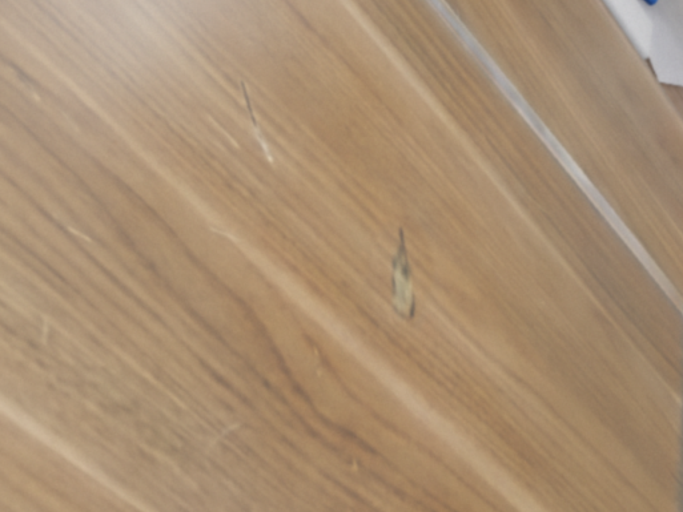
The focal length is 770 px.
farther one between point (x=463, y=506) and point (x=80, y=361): Point (x=463, y=506).
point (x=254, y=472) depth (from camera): 274 mm.
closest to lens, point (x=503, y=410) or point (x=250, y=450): Point (x=250, y=450).
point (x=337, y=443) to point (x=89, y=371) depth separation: 61 mm.
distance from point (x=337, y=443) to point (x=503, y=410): 120 mm.
